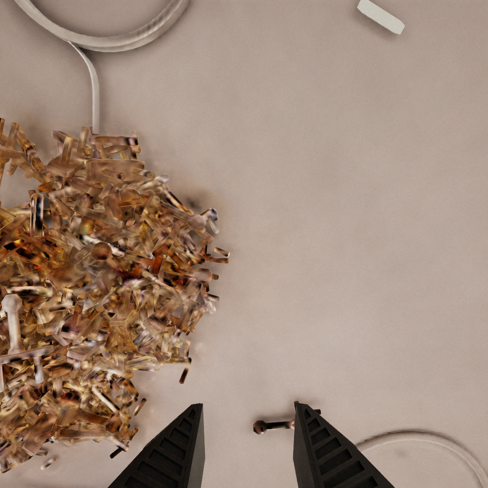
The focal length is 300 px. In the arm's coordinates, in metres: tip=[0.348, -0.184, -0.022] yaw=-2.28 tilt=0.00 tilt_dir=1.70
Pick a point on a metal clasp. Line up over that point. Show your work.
Metal clasp: at (257, 427)
Spot straight below the gripper: (247, 350)
Error right in the picture ~ 0.006 m
Error up in the picture ~ -0.047 m
Picture right, in the arm's axes = (cos(yaw), sin(yaw)) = (cos(-2.28), sin(-2.28)) = (-0.651, -0.759)
Picture up, in the arm's axes = (-sin(yaw), cos(yaw)) = (0.759, -0.651)
Move = error right * picture right + error up * picture up = 0.006 * (-0.651, -0.759) + (-0.047) * (0.759, -0.651) = (-0.040, 0.026) m
Goal = tip + move = (0.348, -0.184) + (-0.040, 0.026) = (0.308, -0.158) m
Distance to move = sqrt((-0.040)**2 + 0.026**2) = 0.048 m
Already lined up (within 0.02 m)? 0.048 >= 0.02, so no
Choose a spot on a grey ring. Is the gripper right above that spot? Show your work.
Grey ring: at (135, 39)
Spot straight below the gripper: (247, 350)
Error right in the picture ~ -0.048 m
Error up in the picture ~ 0.151 m
Picture right, in the arm's axes = (cos(yaw), sin(yaw)) = (cos(-2.28), sin(-2.28)) = (-0.651, -0.759)
Picture up, in the arm's axes = (-sin(yaw), cos(yaw)) = (0.759, -0.651)
Move = error right * picture right + error up * picture up = -0.048 * (-0.651, -0.759) + 0.151 * (0.759, -0.651) = (0.146, -0.062) m
Goal = tip + move = (0.348, -0.184) + (0.146, -0.062) = (0.494, -0.246) m
Distance to move = sqrt(0.146**2 + (-0.062)**2) = 0.159 m
Lined up (within 0.02 m)? 0.159 >= 0.02, so no
